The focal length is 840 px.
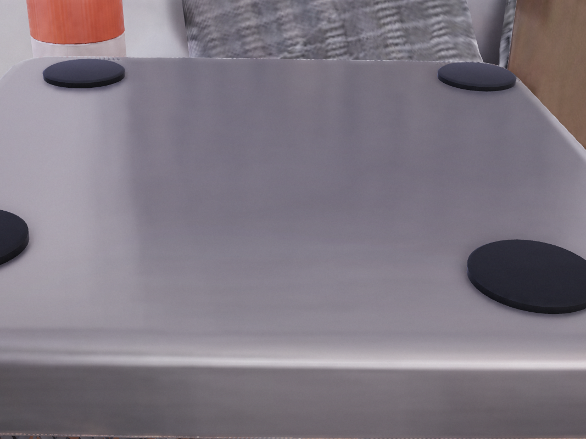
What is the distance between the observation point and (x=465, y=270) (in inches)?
2.57

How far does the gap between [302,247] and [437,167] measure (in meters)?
0.022

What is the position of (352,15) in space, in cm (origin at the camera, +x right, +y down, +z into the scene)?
(9.8, -33.5, 137.5)

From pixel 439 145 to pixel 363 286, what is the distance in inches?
1.21

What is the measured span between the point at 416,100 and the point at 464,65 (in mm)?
15

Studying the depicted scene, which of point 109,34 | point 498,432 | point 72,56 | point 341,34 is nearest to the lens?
point 498,432

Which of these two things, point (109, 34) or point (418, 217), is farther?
point (109, 34)

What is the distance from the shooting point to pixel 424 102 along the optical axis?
100 mm

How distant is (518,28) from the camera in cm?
34.5

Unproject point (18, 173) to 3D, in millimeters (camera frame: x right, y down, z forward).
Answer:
(-26, -4, 78)

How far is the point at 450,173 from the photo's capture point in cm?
8.2

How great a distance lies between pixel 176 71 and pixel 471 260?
5.7cm

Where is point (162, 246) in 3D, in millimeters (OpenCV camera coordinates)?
(-10, 2, 67)

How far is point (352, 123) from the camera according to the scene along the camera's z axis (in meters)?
0.094

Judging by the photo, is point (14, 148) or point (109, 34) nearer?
point (14, 148)

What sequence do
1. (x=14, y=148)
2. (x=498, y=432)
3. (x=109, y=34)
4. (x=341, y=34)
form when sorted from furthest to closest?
1. (x=341, y=34)
2. (x=109, y=34)
3. (x=14, y=148)
4. (x=498, y=432)

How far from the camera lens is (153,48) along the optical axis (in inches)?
77.91

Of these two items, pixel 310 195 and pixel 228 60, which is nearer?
pixel 310 195

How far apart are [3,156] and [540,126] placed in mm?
58

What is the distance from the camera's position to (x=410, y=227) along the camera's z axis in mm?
72

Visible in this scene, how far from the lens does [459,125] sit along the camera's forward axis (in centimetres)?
9.4

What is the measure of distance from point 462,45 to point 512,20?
0.244m

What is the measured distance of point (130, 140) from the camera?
3.41 inches
